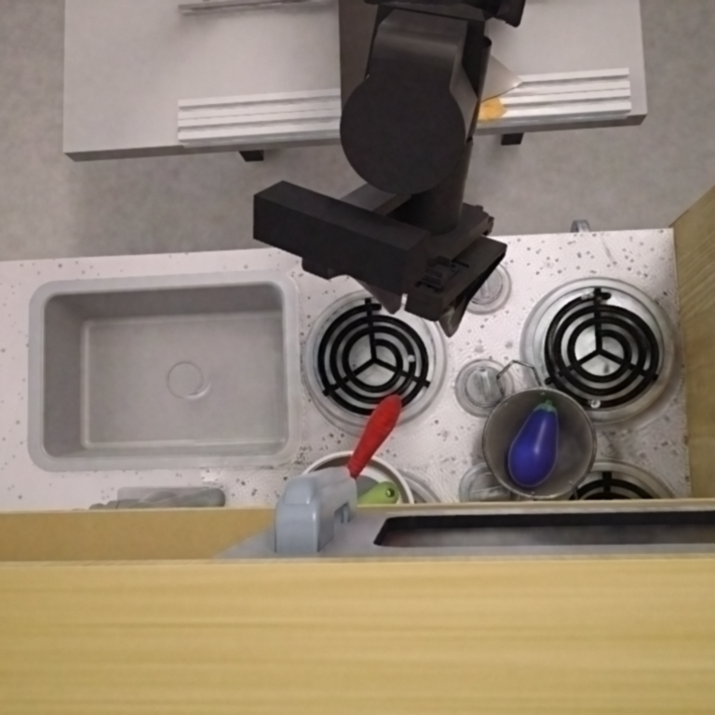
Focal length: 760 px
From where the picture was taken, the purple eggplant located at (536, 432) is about 0.65 m away.
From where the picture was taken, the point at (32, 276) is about 0.76 m away.
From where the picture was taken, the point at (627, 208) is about 1.31 m away.
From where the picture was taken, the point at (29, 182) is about 1.42 m away.
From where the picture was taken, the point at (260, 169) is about 1.38 m away.
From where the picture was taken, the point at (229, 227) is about 1.37 m away.
